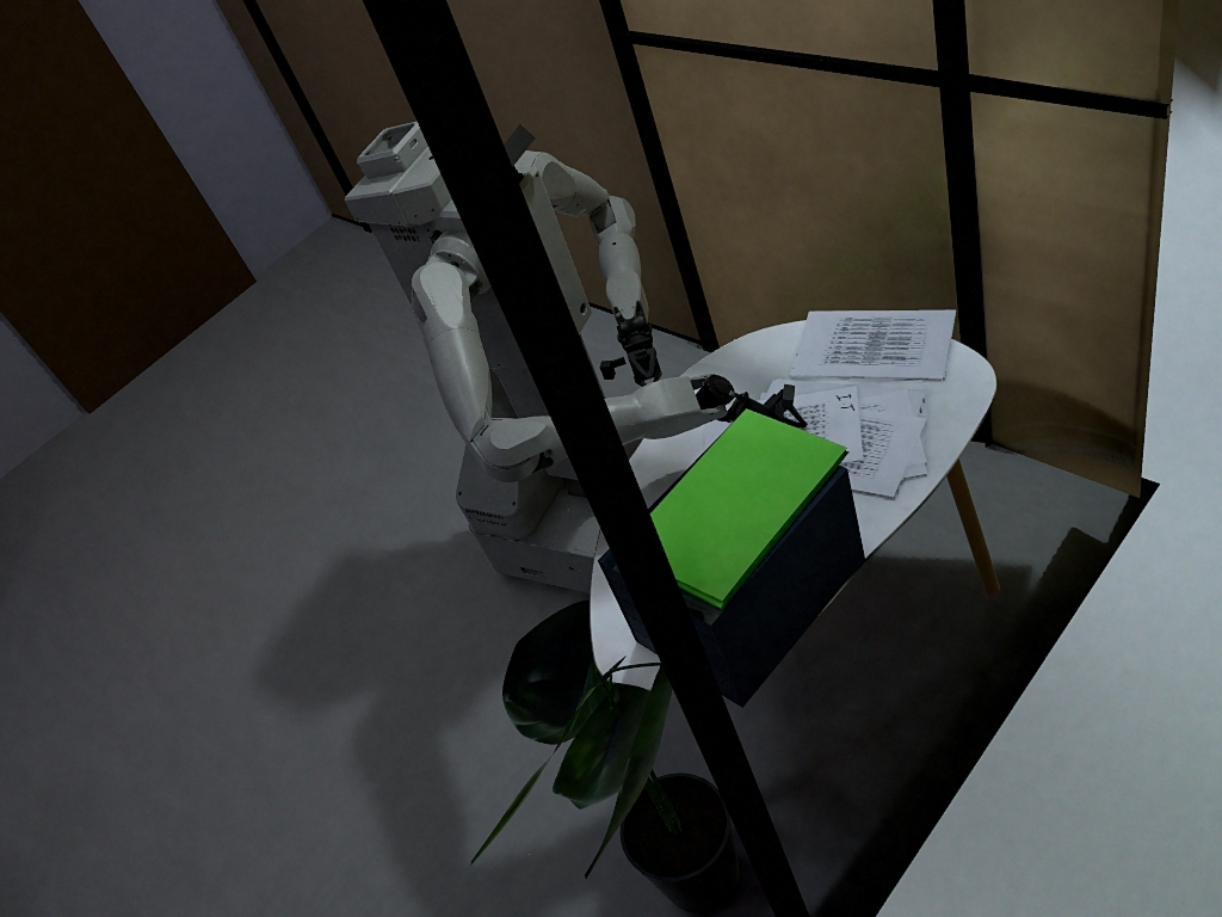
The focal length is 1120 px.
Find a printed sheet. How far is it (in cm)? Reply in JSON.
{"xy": [870, 343], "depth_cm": 248.3}
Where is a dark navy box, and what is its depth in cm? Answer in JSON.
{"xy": [808, 580], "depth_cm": 196.6}
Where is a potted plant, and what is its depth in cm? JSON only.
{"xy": [554, 672], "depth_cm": 243.0}
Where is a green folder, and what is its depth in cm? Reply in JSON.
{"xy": [761, 494], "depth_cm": 191.4}
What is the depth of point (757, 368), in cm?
254.2
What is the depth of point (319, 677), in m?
3.25
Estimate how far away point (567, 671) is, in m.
2.42
